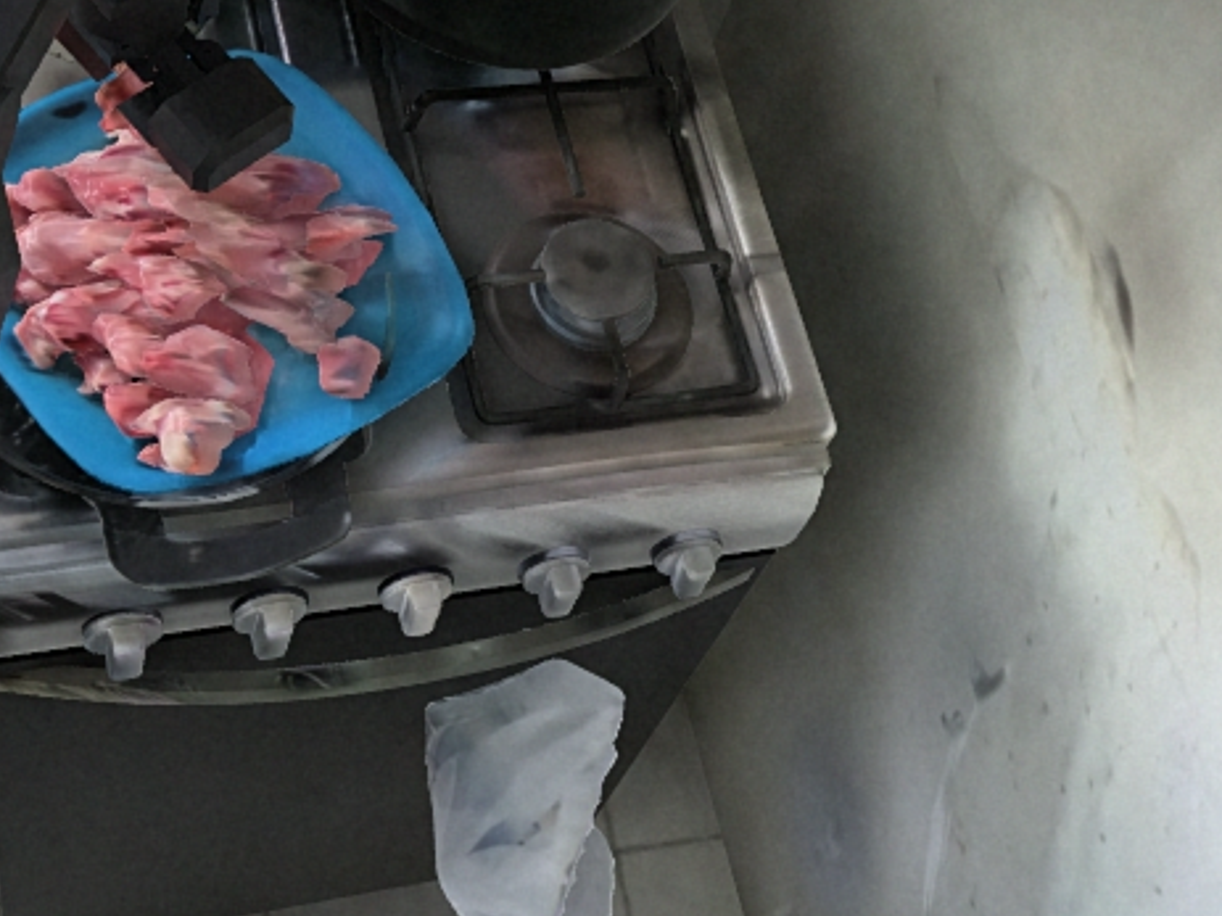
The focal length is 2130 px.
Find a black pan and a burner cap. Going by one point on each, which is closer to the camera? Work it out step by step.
Black pan: pixel (154, 566), depth ≈ 108.0 cm
Burner cap: pixel (608, 257), depth ≈ 123.6 cm
Comparison: 108.0 < 123.6
Answer: black pan
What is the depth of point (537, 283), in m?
1.234
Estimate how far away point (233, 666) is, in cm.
129.3
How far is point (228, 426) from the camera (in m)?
1.097
